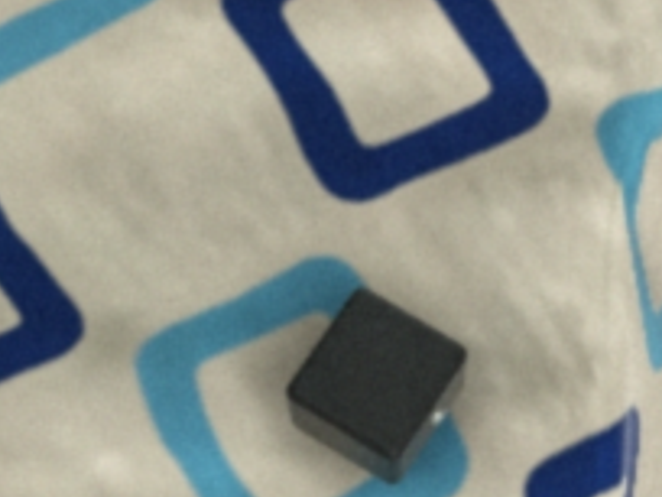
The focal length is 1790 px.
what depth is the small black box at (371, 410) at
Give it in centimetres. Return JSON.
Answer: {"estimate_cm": 27}
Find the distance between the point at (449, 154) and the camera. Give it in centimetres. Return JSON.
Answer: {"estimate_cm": 31}
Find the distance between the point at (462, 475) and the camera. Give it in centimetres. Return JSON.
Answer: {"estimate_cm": 29}
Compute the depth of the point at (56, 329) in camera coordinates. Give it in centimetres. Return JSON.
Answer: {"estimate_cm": 29}
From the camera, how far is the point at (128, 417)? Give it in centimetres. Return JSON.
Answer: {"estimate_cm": 29}
